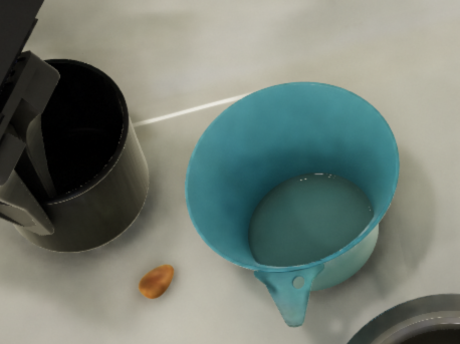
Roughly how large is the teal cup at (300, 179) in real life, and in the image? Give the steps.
Physical size ~ 9.7 cm
Edge pixels: (222, 257), (374, 107)
Size in pixels = sqrt((374 - 222)**2 + (257 - 107)**2) = 214 px
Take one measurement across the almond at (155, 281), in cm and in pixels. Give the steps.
Physical size ~ 1.9 cm
Edge pixels: (143, 294), (171, 266)
Size in pixels = sqrt((171 - 143)**2 + (294 - 266)**2) = 40 px
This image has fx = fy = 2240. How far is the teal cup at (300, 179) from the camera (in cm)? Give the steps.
Depth = focal length * physical size / size in pixels = 2240 * 9.7 / 214 = 101.5 cm
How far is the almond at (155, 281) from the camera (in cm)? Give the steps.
Depth = focal length * physical size / size in pixels = 2240 * 1.9 / 40 = 106.4 cm
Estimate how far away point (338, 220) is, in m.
1.052
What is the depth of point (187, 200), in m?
1.012
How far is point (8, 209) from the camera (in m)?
1.018
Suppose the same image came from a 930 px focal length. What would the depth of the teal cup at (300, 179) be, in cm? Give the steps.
Depth = focal length * physical size / size in pixels = 930 * 9.7 / 214 = 42.2 cm
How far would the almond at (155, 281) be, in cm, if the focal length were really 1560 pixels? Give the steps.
Depth = focal length * physical size / size in pixels = 1560 * 1.9 / 40 = 74.1 cm
